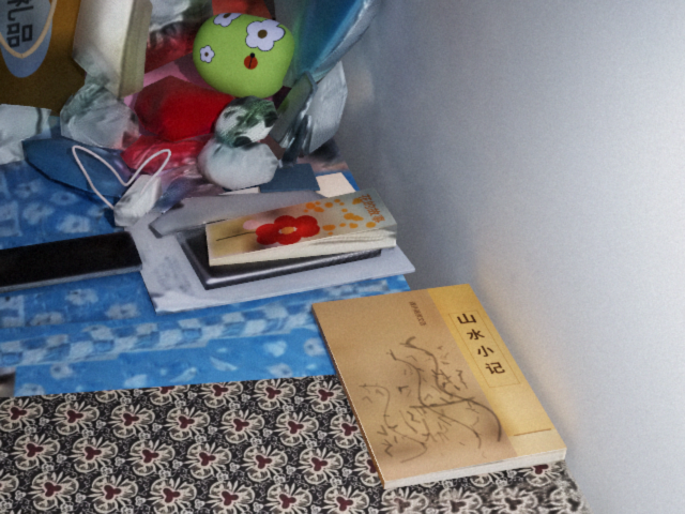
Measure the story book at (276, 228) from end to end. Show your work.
Real size ≈ 20.3 cm
Opposite edges: (206, 236), (392, 216)
Size in pixels = √((392 - 206)² + (236 - 216)²) = 187 px
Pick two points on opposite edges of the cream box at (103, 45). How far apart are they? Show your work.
Real size ≈ 9.4 cm
Opposite edges: (74, 42), (145, 50)
Size in pixels = √((145 - 74)² + (50 - 42)²) = 71 px
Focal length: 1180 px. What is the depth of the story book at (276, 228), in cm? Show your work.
Depth = focal length × real size / size in pixels = 1180 × 20.3 / 187 = 128.1 cm
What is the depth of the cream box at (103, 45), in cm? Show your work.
Depth = focal length × real size / size in pixels = 1180 × 9.4 / 71 = 156.2 cm
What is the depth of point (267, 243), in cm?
126.1
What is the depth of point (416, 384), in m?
1.110
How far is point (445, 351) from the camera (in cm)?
114.9
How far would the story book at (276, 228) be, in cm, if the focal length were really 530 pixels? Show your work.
Depth = focal length × real size / size in pixels = 530 × 20.3 / 187 = 57.5 cm
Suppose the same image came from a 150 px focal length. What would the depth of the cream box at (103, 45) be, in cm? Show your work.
Depth = focal length × real size / size in pixels = 150 × 9.4 / 71 = 19.9 cm
